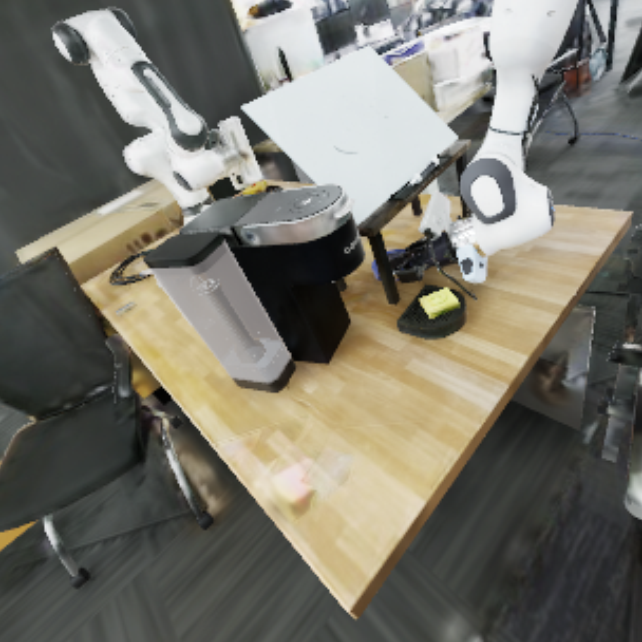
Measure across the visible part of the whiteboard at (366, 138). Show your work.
Real span ≈ 32.5 cm
Opposite edges: (304, 76), (417, 189)
Apparent span = √((417 - 304)² + (189 - 76)²) = 160 px
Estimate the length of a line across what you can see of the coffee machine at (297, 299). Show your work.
Real span ≈ 32.4 cm
Opposite edges: (259, 194), (320, 362)
Apparent span = √((320 - 259)² + (362 - 194)²) = 179 px
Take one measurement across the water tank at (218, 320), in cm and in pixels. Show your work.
Real span ≈ 12.2 cm
Opposite edges: (198, 333), (257, 298)
Apparent span = √((257 - 198)² + (333 - 298)²) = 69 px
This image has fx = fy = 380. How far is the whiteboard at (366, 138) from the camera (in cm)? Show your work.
Distance from the camera = focal length · real span / apparent span = 380 · 32.5 / 160 = 77.2 cm
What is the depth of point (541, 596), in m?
0.945
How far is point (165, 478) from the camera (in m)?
1.567
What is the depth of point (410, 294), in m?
0.823
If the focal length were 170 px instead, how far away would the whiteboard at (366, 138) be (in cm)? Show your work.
Distance from the camera = focal length · real span / apparent span = 170 · 32.5 / 160 = 34.5 cm
